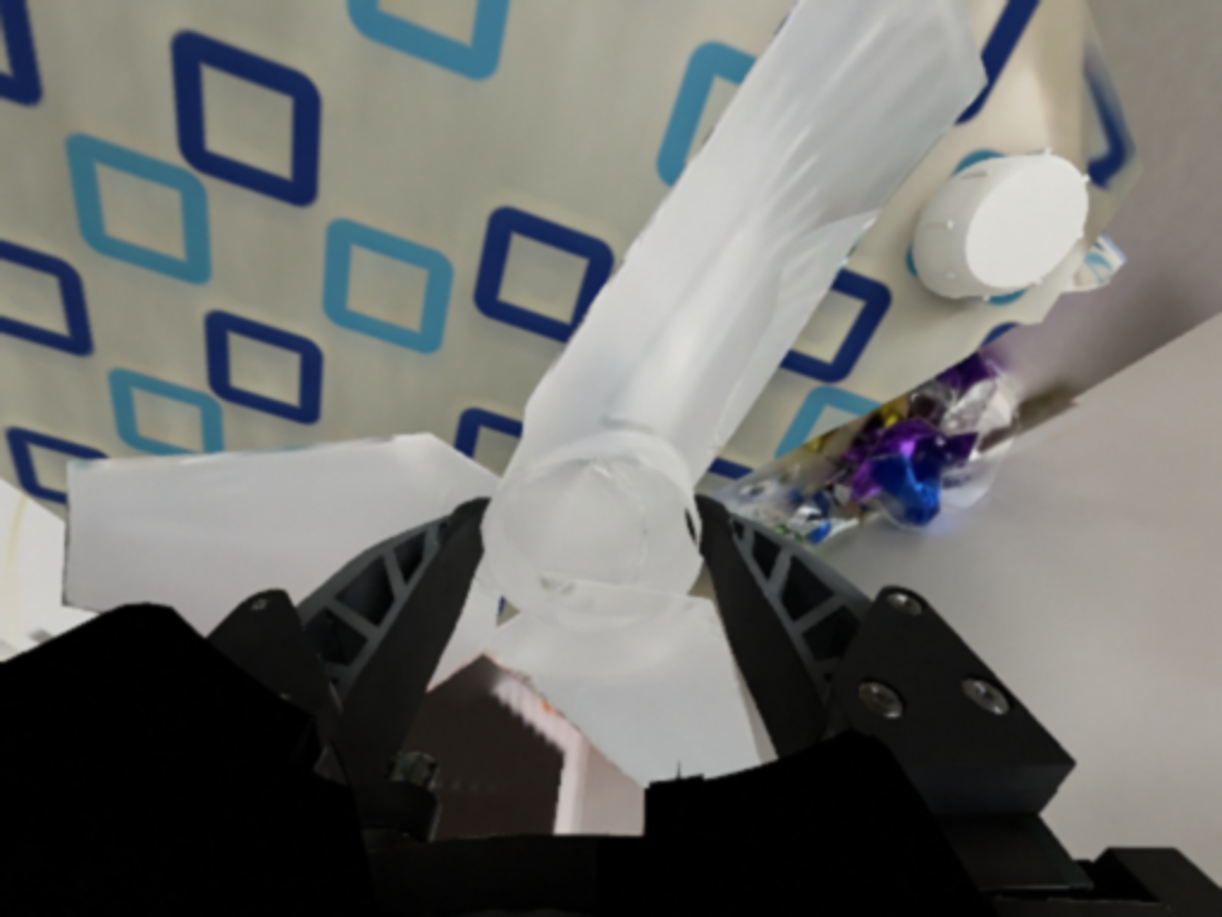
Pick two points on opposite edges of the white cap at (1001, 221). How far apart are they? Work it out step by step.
Real size ≈ 4.5 cm
Edge pixels: (986, 160), (1018, 291)
Apparent size = √((1018 - 986)² + (291 - 160)²) = 135 px
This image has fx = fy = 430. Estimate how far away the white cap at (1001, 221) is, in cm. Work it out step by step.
Distance from the camera = focal length × real size / apparent size = 430 × 4.5 / 135 = 14.3 cm
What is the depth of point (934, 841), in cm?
1.2
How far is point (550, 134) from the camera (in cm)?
15.3
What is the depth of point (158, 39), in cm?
14.6
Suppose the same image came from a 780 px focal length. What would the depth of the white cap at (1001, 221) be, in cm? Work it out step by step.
Distance from the camera = focal length × real size / apparent size = 780 × 4.5 / 135 = 26.0 cm
